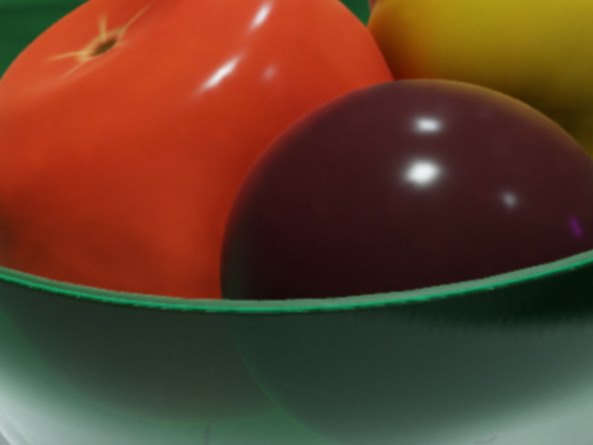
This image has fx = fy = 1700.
Would you say the spot at [61, 23] lies more than 0.4 m from where the camera is?
1: No
2: Yes
1
Based on this photo, what's the distance between the spot at [61, 23] and the spot at [478, 162]?
1: 0.10 m
2: 0.18 m
1
From this vantage point, how far off is the spot at [280, 241]?
1: 0.21 m
2: 0.33 m
1
What distance is there between the spot at [379, 278] and the spot at [536, 252], in metres?
0.02 m.
Report the depth value at the spot at [70, 155].
1: 0.75 m
2: 0.24 m
3: 0.43 m
2
